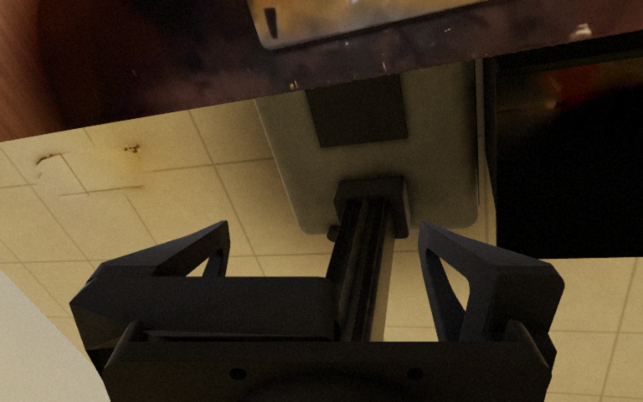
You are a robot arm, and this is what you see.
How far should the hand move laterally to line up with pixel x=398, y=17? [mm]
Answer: Right: 47 mm.
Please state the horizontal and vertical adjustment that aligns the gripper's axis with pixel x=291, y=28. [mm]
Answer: Left: 21 mm; up: 74 mm.
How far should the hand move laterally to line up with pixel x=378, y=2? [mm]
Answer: Right: 34 mm.
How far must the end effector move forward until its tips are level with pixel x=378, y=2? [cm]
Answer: 12.4 cm.
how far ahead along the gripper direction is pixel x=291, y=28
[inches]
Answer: 5.5 in.
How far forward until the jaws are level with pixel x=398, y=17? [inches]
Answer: 4.8 in.
